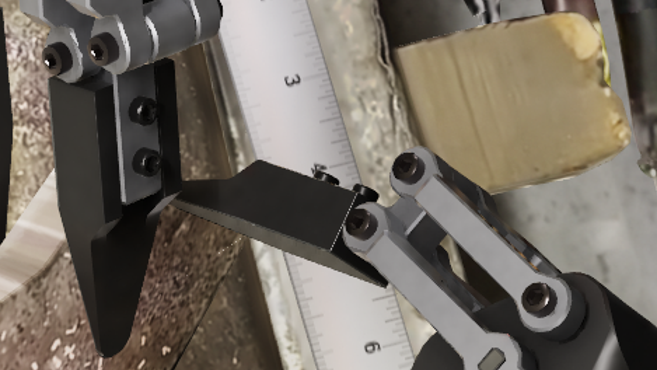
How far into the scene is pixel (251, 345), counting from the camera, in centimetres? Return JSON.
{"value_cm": 63.4}

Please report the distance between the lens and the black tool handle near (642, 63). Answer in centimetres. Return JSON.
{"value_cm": 91.3}

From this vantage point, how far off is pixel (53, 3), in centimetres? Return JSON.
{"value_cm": 42.9}

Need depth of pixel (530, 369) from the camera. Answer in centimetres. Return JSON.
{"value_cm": 41.9}

